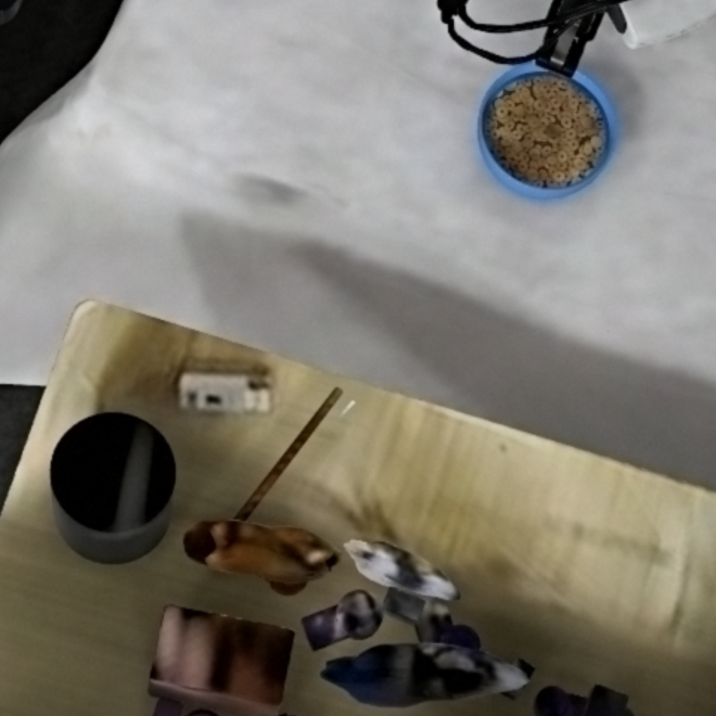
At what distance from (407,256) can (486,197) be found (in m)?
0.071

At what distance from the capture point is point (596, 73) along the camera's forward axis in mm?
1780

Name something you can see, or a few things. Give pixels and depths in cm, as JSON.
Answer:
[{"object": "reddish-brown box", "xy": [255, 654], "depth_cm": 149.9}, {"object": "crumpled orange-brown wrapper", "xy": [279, 551], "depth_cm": 155.5}, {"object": "black cylindrical container", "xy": [106, 487], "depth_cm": 148.5}, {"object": "blue bowl", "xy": [524, 143], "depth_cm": 172.6}]

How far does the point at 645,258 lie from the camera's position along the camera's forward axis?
1.739 m

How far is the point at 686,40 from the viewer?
1.790 metres

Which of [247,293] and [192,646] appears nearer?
[192,646]

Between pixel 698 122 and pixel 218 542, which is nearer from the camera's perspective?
pixel 218 542

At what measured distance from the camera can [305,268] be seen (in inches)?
70.69

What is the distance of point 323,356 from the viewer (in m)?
1.898

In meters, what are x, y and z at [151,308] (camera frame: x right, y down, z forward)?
(-0.161, -0.038, 1.896)

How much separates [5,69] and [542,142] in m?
0.939

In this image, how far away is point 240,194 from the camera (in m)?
1.740

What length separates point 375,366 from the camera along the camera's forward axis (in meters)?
1.895

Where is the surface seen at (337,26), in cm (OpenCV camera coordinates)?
(-1.5, -24.1, 177.2)

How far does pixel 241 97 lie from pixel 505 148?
191 mm

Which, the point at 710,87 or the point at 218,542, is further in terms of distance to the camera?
the point at 710,87

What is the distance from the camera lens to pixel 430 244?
173.4 centimetres

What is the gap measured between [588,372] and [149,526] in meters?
0.433
